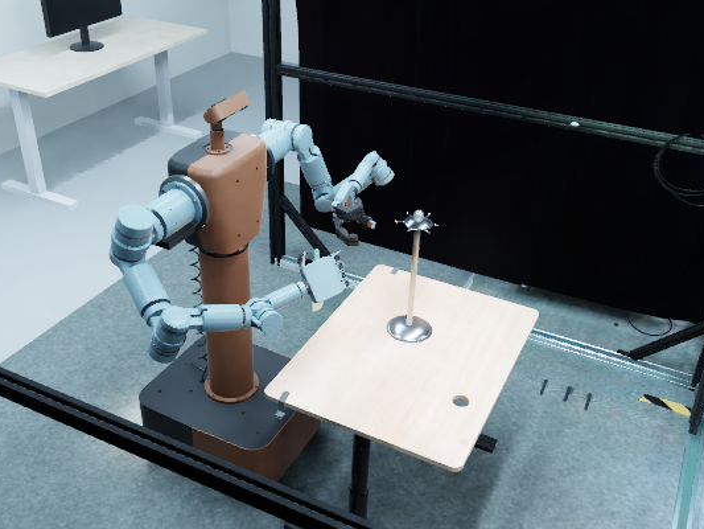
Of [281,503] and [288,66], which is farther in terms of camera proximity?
[288,66]

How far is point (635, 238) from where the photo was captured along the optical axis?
3.36 m

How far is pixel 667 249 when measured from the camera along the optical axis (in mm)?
3369

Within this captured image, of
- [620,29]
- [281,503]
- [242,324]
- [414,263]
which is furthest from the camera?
[620,29]

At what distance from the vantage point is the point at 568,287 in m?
3.59

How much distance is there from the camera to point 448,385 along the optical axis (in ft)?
7.30

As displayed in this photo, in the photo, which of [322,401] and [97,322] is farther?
[97,322]

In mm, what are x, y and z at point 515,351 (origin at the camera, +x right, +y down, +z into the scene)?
(506, 268, 2373)

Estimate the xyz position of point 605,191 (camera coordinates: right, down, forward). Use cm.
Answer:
(109.4, -31.7, 332.3)

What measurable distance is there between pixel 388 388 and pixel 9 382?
3.453 ft

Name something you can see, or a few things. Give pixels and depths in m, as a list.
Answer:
- utensil stand (403, 333): 2.403 m

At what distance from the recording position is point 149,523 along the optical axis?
98.71 inches

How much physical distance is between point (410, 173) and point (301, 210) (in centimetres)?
72.3

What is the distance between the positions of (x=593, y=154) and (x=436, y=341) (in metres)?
1.39

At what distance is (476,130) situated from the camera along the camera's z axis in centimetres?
352.6

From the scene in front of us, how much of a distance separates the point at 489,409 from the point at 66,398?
1159mm

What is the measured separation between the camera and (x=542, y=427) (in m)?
2.95

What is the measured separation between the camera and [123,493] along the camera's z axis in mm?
2606
